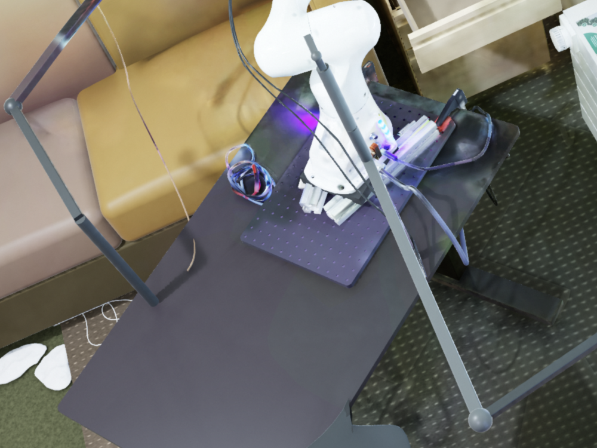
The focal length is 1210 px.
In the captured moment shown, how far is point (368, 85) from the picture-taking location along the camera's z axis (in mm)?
2822

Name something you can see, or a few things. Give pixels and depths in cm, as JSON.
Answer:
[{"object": "white flat blob", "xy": [9, 367], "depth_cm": 364.9}, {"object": "cord", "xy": [452, 163], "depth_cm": 258.3}]

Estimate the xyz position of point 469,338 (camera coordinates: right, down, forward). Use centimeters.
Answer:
(45.6, 30.5, 320.9)

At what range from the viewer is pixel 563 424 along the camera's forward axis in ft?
9.852

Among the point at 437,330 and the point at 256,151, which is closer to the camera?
the point at 437,330

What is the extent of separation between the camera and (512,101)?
11.715 feet

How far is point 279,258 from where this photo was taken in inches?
103.72

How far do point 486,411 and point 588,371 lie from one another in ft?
4.498

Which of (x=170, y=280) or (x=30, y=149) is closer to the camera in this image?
(x=170, y=280)

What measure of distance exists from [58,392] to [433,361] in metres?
1.137

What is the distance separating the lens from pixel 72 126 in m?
3.473

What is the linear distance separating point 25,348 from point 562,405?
1.632 m

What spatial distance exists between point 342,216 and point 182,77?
99.2 cm

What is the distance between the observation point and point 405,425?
3.137m

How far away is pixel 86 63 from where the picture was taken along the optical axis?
11.461 feet

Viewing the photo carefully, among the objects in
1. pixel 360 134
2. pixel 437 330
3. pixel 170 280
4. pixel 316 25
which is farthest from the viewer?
pixel 170 280

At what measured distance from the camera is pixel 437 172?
8.610 feet

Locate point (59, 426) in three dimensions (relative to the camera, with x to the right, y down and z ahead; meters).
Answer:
(-0.695, 0.588, 3.505)
